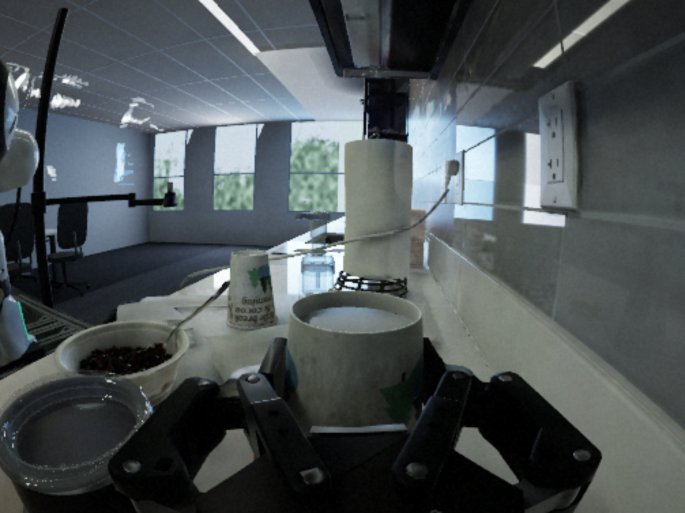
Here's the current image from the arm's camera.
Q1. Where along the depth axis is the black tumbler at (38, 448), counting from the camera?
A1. ~8.5 centimeters.

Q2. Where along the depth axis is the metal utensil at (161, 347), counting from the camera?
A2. ~32.7 centimeters.

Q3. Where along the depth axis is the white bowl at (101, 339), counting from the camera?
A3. ~33.2 centimeters.

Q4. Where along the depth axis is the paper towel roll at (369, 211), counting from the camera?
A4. ~68.4 centimeters.

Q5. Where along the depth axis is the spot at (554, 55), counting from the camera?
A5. ~24.7 centimeters.

